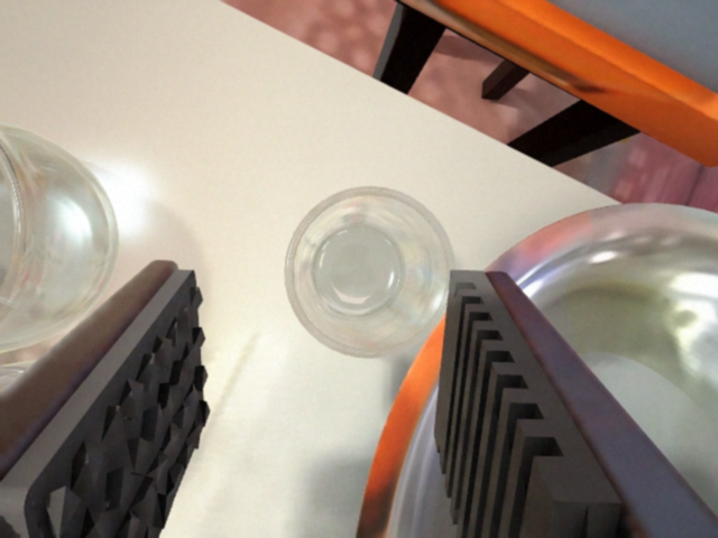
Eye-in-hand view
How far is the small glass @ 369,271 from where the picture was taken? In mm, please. 205 millimetres
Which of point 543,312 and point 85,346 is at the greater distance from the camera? point 543,312
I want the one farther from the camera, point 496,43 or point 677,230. point 496,43
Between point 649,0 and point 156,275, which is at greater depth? point 649,0
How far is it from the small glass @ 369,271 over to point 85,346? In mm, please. 159 millimetres
